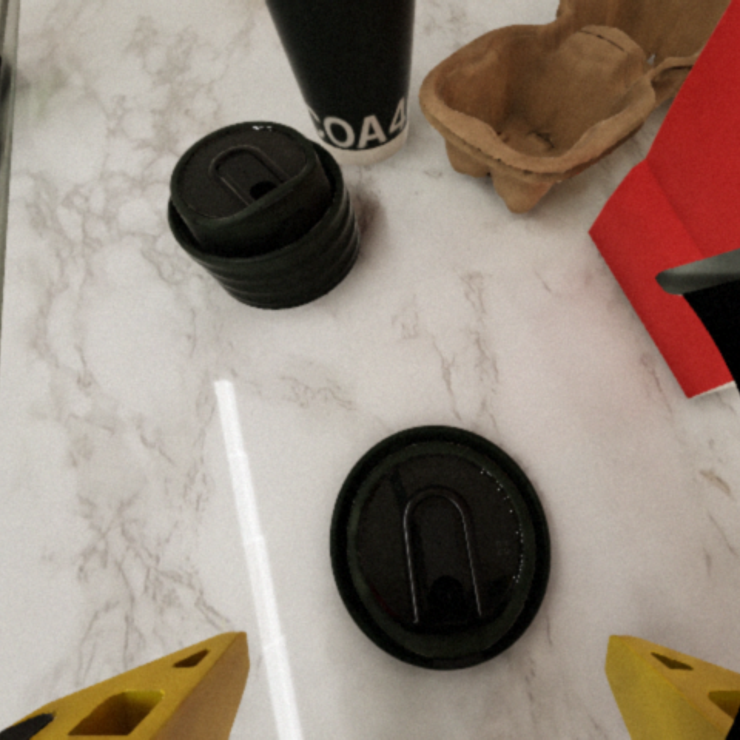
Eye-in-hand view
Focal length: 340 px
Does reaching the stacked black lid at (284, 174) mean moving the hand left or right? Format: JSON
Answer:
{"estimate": "left"}
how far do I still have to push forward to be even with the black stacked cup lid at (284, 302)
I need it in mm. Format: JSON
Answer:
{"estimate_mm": 115}
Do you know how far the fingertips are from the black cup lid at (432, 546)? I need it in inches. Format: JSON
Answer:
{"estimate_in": 1.4}
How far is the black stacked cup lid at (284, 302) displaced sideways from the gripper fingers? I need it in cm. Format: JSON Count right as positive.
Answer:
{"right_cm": -7.1}
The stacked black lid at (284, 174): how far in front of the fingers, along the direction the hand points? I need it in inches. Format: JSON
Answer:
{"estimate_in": 3.9}
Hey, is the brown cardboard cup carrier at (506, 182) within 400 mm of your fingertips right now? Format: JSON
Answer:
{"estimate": true}
